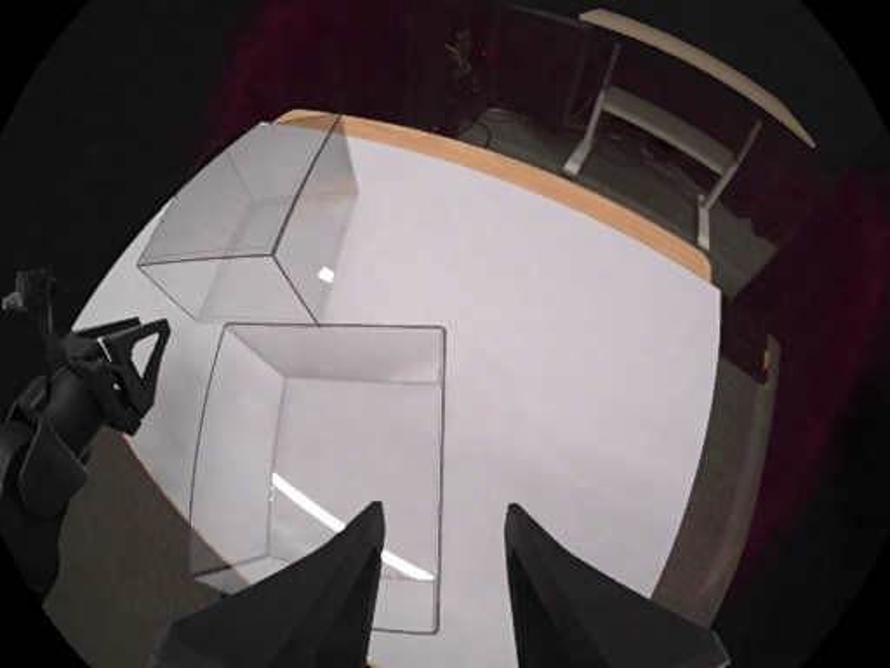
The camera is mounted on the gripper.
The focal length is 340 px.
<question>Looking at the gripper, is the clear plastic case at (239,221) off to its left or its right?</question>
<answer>left</answer>
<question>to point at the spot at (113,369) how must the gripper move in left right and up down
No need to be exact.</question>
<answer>24 cm left, then 2 cm up</answer>
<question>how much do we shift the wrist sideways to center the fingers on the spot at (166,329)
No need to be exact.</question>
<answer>25 cm left</answer>
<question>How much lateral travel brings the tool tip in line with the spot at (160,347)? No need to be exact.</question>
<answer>24 cm left</answer>
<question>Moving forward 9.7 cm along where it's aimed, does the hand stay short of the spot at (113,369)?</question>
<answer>no</answer>
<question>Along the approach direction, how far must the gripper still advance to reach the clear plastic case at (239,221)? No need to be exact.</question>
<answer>14 cm</answer>
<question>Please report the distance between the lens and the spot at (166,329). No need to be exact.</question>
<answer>22 cm</answer>
